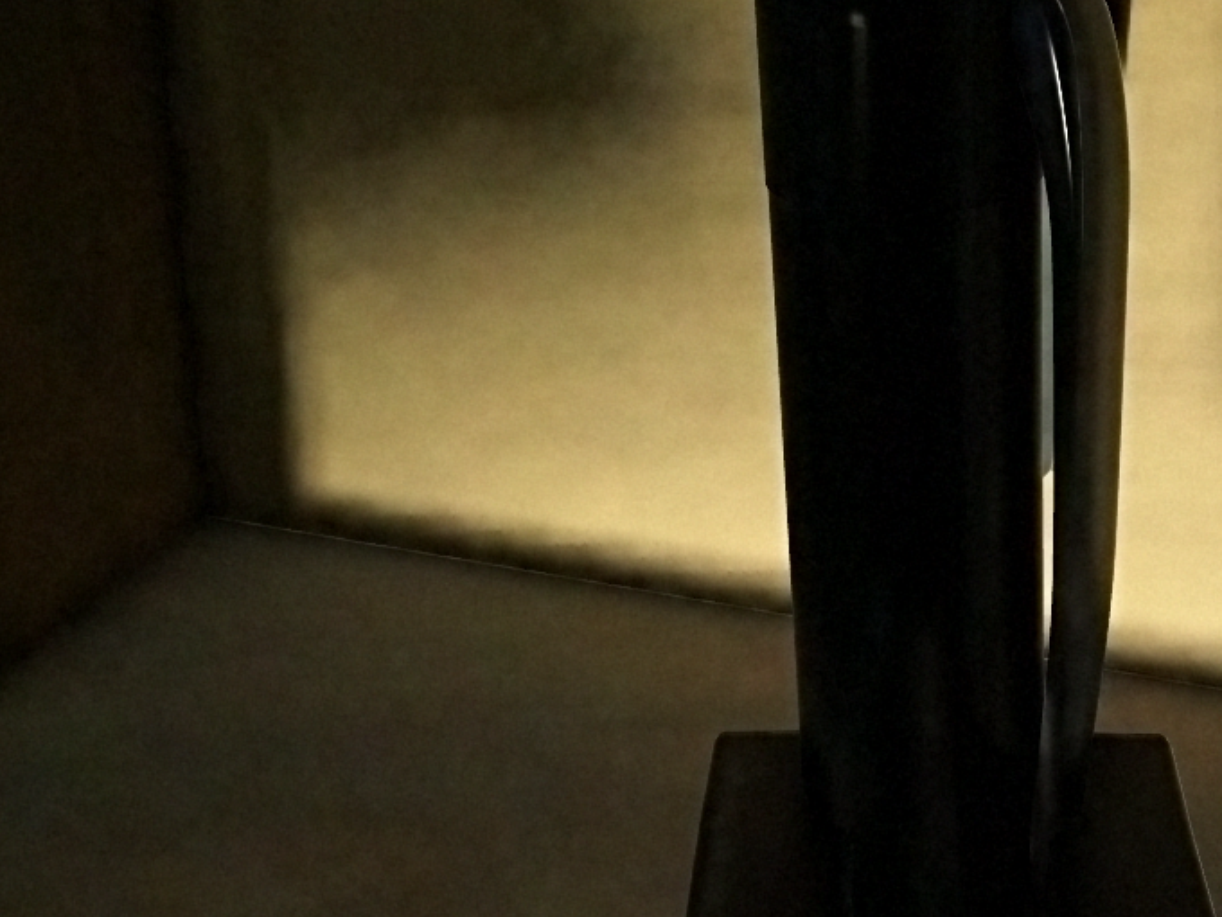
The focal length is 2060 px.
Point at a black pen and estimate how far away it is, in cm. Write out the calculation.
Position in the image: (897, 227)
Opposite edges: (780, 387), (1122, 367)
Apparent size = sqrt((1122 - 780)^2 + (387 - 367)^2) = 343 px
Real size ≈ 1.5 cm
Distance = focal length * real size / apparent size = 2060 * 1.5 / 343 = 9.0 cm
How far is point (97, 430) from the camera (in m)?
0.33
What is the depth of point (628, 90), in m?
0.31
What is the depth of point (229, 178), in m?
0.34
